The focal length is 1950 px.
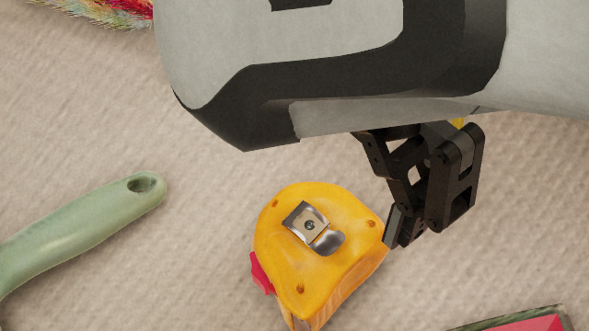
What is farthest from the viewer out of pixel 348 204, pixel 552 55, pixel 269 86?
pixel 348 204

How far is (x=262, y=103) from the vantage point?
680 millimetres

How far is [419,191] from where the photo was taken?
3.137 feet

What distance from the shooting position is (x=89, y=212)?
1076mm

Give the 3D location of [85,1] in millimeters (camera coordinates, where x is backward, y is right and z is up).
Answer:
(-1158, -124, 97)

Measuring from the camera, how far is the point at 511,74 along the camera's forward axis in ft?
1.793

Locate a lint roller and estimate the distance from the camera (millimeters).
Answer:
(116, 211), 1083 millimeters

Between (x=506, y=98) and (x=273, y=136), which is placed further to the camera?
(x=273, y=136)

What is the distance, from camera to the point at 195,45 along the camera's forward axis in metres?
0.702

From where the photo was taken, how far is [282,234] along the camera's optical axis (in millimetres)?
1058

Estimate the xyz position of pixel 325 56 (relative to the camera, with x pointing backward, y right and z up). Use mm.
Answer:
(-618, 10, 34)

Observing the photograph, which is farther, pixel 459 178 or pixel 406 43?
pixel 459 178

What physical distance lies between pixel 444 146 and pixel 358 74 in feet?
1.028

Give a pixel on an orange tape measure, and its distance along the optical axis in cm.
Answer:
[310, 256], 105.0 cm

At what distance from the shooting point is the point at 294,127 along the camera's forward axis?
71.8 cm

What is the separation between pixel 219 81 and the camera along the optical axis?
0.698 m

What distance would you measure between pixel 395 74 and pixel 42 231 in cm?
52.0

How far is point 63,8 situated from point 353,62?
0.586 m
